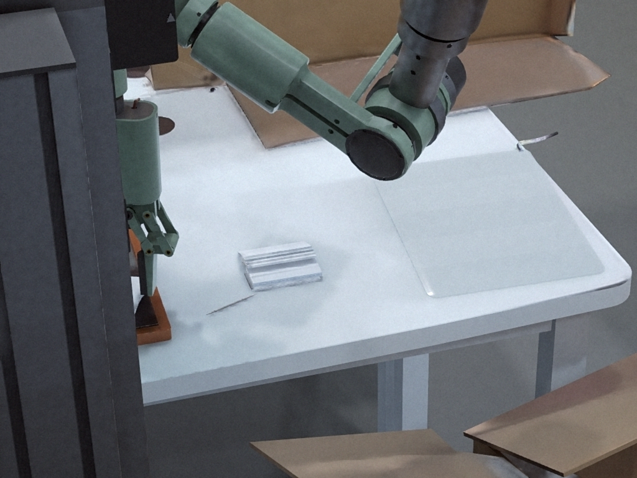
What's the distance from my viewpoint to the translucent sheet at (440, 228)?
173 centimeters

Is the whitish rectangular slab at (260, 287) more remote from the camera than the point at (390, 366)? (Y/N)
N

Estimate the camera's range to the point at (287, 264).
167 centimeters

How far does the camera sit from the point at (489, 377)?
274 centimeters

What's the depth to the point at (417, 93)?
142 centimeters

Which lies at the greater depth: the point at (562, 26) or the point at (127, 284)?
the point at (562, 26)

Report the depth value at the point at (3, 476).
98 centimeters

